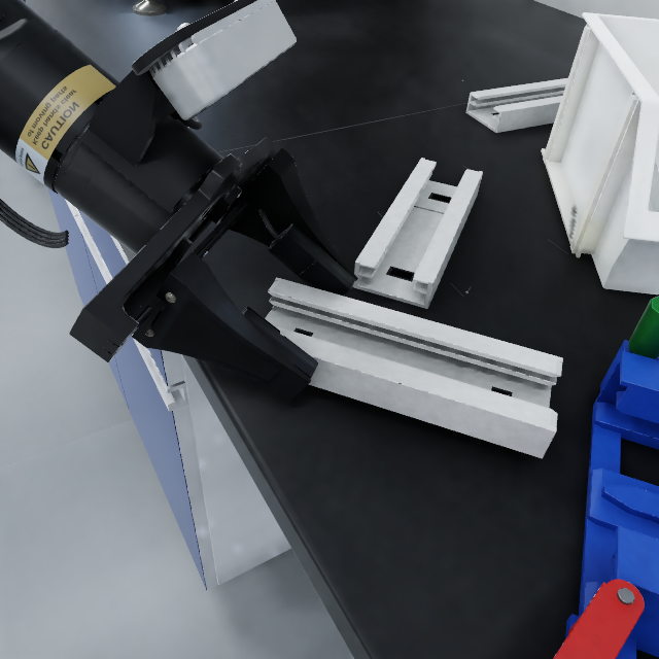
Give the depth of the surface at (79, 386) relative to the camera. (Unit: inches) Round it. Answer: 50 inches
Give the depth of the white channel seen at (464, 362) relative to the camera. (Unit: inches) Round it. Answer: 12 inches
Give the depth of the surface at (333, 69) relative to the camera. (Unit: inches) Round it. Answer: 25 inches
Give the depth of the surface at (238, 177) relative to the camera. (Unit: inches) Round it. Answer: 11 inches
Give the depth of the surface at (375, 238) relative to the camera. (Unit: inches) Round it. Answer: 15 inches
